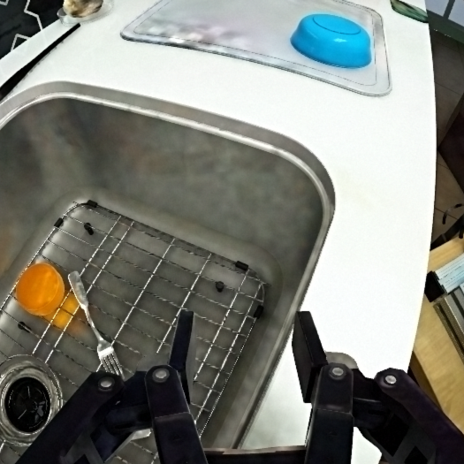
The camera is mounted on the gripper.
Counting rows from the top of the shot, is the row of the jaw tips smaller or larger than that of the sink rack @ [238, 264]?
Larger.
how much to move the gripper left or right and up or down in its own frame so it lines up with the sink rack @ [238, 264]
0.6 cm right, then 12.0 cm down.
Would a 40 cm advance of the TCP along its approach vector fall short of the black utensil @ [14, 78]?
No.
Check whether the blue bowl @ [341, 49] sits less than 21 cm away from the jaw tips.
No.
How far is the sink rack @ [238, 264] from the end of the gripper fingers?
Around 32.8 cm.
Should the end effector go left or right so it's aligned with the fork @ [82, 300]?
Left.
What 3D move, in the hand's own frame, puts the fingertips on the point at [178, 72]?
6.7 cm left, then 14.0 cm up, then 28.9 cm forward.
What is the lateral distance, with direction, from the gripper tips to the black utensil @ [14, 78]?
29.4 cm left.
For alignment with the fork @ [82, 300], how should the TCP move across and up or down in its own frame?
21.1 cm left, then 14.9 cm down.
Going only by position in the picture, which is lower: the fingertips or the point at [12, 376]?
The point at [12, 376].
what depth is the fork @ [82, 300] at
Around 44.3 cm.
